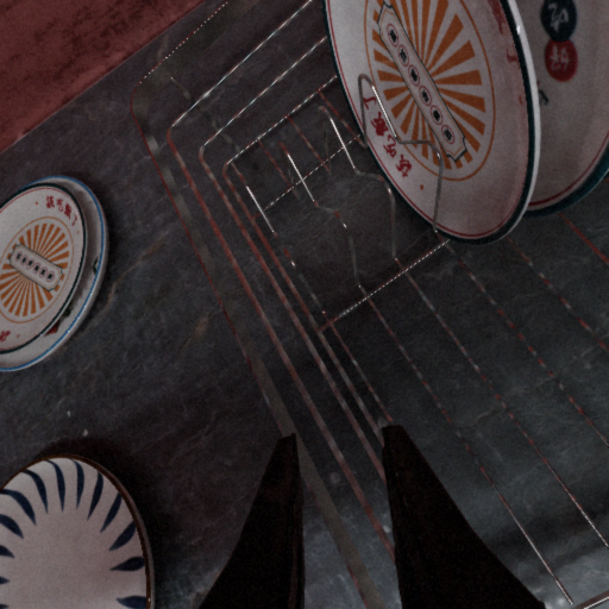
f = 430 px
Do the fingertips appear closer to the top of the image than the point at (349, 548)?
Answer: yes
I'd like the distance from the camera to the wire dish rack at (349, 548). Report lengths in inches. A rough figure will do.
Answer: about 7 in
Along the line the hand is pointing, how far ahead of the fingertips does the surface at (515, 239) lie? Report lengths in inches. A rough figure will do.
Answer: about 8 in
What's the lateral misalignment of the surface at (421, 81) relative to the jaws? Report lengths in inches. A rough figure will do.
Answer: 2 in right
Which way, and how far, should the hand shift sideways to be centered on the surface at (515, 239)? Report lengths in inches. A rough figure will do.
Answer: 5 in right
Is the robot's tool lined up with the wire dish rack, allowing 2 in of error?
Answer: no
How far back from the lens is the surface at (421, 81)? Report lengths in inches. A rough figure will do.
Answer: about 9 in
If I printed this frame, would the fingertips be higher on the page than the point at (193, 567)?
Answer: yes
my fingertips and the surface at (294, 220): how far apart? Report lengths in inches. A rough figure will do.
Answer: about 11 in
